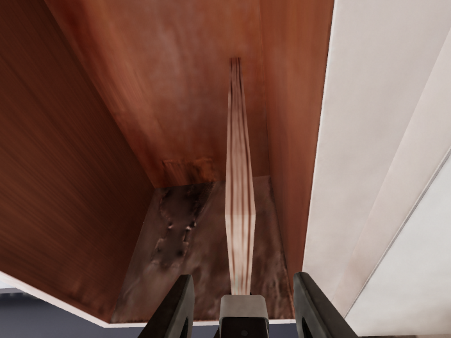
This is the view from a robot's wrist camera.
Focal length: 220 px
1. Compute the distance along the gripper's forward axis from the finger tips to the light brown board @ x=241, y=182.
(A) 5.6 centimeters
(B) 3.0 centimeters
(A) 5.6 centimeters
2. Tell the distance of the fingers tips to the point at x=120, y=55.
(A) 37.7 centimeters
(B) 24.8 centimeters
(A) 37.7 centimeters
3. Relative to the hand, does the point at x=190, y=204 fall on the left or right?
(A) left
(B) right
(A) left
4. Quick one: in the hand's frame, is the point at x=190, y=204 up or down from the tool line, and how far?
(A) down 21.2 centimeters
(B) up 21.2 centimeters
(A) down 21.2 centimeters
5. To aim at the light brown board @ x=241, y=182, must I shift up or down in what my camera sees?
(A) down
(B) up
(B) up
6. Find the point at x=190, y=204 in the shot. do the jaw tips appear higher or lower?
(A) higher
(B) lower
(B) lower
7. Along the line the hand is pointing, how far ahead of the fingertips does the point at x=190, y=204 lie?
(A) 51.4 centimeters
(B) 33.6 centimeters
(B) 33.6 centimeters
